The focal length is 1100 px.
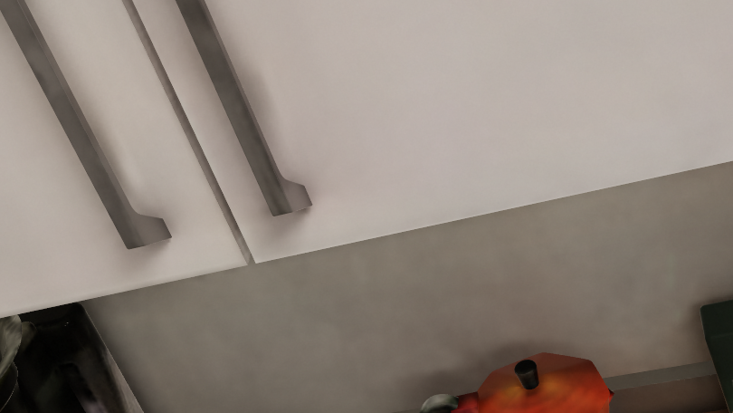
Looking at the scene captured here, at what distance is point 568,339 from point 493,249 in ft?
0.385

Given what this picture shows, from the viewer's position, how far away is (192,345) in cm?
106.1

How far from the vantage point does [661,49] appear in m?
0.501

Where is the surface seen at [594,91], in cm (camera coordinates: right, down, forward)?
(10.7, -5.4, 51.6)

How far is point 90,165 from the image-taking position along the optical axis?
541 millimetres

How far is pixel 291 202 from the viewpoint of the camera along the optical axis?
54.2 centimetres

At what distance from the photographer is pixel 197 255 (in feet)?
1.966

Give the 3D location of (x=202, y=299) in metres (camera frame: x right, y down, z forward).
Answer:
(-0.154, 0.087, 1.028)

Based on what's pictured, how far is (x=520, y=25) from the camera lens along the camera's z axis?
50.3 cm

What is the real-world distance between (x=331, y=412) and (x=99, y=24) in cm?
63.3

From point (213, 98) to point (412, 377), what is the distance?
558mm

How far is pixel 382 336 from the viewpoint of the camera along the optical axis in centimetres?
102.4

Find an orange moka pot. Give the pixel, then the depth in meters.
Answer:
(556, 392), 0.831 meters

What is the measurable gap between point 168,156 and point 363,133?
103 mm

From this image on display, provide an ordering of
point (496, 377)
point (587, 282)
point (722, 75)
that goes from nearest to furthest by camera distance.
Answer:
point (722, 75) < point (496, 377) < point (587, 282)

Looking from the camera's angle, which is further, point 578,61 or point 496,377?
point 496,377

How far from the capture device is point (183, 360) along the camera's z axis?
1.073 meters

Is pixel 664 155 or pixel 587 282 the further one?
pixel 587 282
